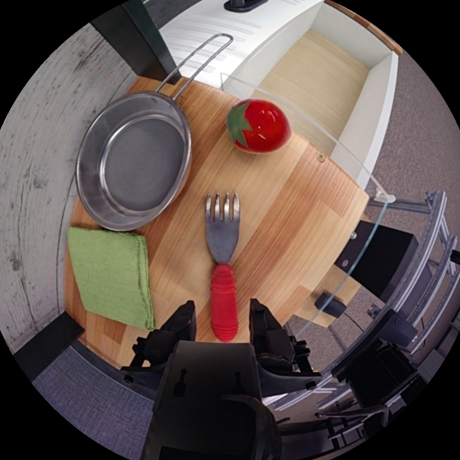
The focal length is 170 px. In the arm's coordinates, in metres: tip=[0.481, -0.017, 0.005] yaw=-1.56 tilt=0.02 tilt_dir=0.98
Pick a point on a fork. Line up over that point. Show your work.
Fork: at (221, 239)
Going straight down, the gripper lands at: (223, 305)
Offset right in the image ≈ -0.001 m
Offset up in the image ≈ 0.049 m
Image right, in the arm's axes = (cos(yaw), sin(yaw)) = (cos(-1.56), sin(-1.56)) = (0.011, -1.000)
Image up, in the arm's axes = (-sin(yaw), cos(yaw)) = (1.000, 0.011)
Move = offset right * image right + offset up * image up = -0.001 * (0.011, -1.000) + 0.049 * (1.000, 0.011) = (0.049, 0.002) m
Target = tip + move = (0.481, -0.017) + (0.049, 0.002) = (0.530, -0.015) m
Distance to move = sqrt(0.049^2 + 0.002^2) = 0.049 m
Lined up to begin with (within 0.02 m)? 0.049 >= 0.02, so no
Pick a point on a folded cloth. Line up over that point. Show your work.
Folded cloth: at (114, 263)
Going straight down, the gripper lands at: (223, 305)
Offset right in the image ≈ -0.099 m
Offset up in the image ≈ 0.027 m
Image right, in the arm's axes = (cos(yaw), sin(yaw)) = (cos(-1.56), sin(-1.56)) = (0.011, -1.000)
Image up, in the arm's axes = (-sin(yaw), cos(yaw)) = (1.000, 0.011)
Move = offset right * image right + offset up * image up = -0.099 * (0.011, -1.000) + 0.027 * (1.000, 0.011) = (0.026, 0.099) m
Target = tip + move = (0.481, -0.017) + (0.026, 0.099) = (0.507, 0.082) m
Distance to move = sqrt(0.026^2 + 0.099^2) = 0.102 m
Lined up to begin with (within 0.02 m)? 0.102 >= 0.02, so no
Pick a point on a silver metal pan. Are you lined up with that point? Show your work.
Silver metal pan: at (134, 152)
Going straight down, the gripper lands at: (223, 305)
Offset right in the image ≈ -0.074 m
Offset up in the image ≈ 0.120 m
Image right, in the arm's axes = (cos(yaw), sin(yaw)) = (cos(-1.56), sin(-1.56)) = (0.011, -1.000)
Image up, in the arm's axes = (-sin(yaw), cos(yaw)) = (1.000, 0.011)
Move = offset right * image right + offset up * image up = -0.074 * (0.011, -1.000) + 0.120 * (1.000, 0.011) = (0.119, 0.075) m
Target = tip + move = (0.481, -0.017) + (0.119, 0.075) = (0.600, 0.058) m
Distance to move = sqrt(0.119^2 + 0.075^2) = 0.141 m
Lined up (within 0.02 m)? 0.141 >= 0.02, so no
